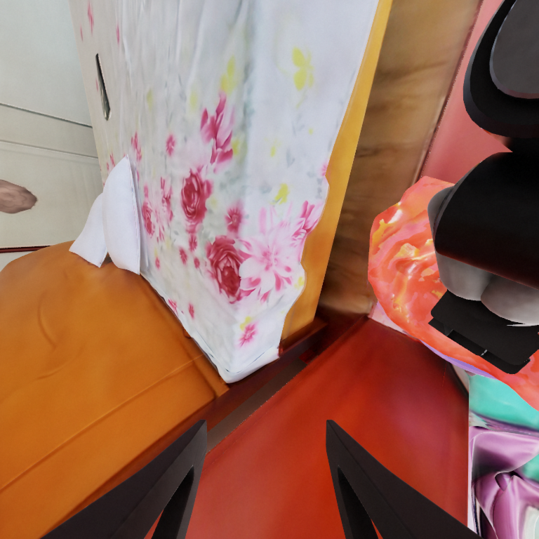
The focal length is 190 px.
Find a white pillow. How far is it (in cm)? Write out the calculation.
Pixel: (122, 253)
Opposite edges: (114, 167), (125, 269)
Size in pixels = sqrt((125 - 114)^2 + (269 - 167)^2) = 103 px
Physical size ≈ 41.4 cm
Depth = focal length * physical size / size in pixels = 190 * 41.4 / 103 = 76.4 cm
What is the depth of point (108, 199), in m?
0.810
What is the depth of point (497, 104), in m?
0.069
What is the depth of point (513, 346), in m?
0.152
